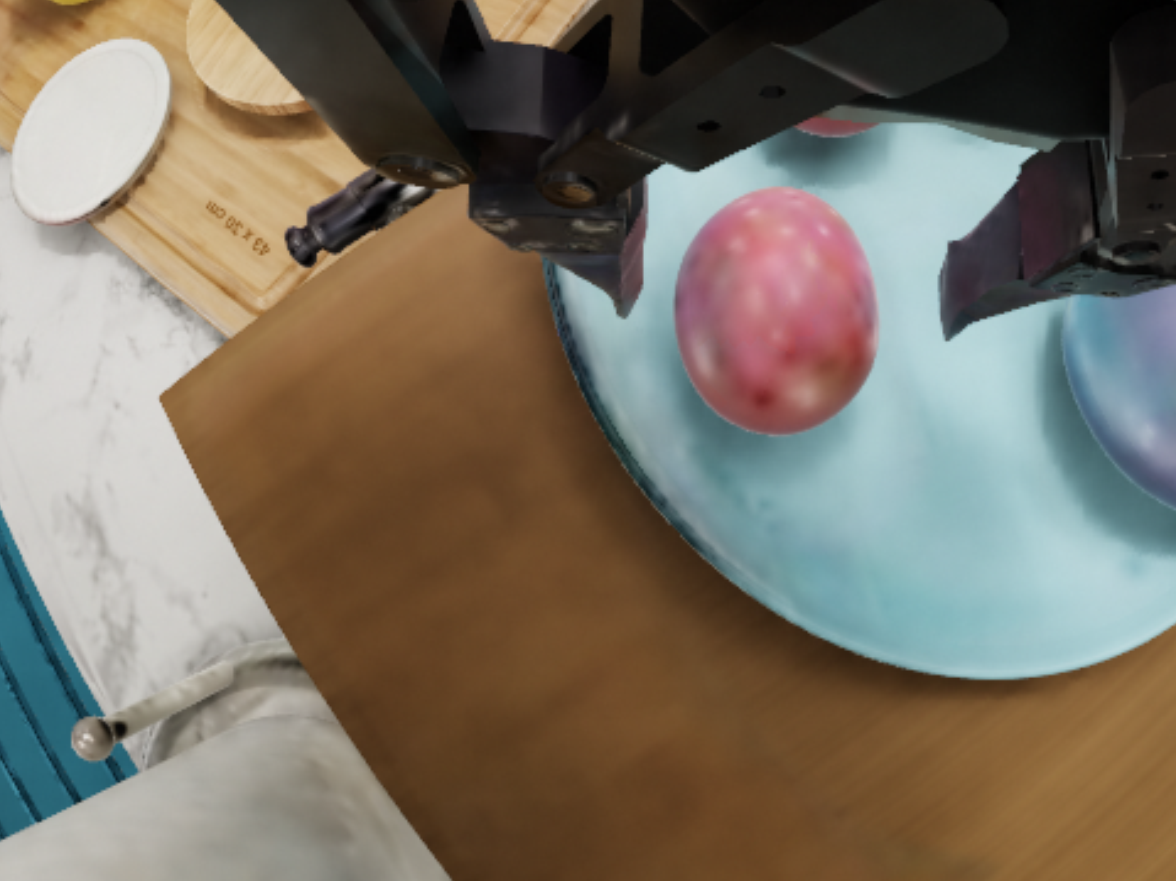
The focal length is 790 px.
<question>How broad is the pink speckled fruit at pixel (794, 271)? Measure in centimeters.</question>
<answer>Maybe 4.9cm.</answer>
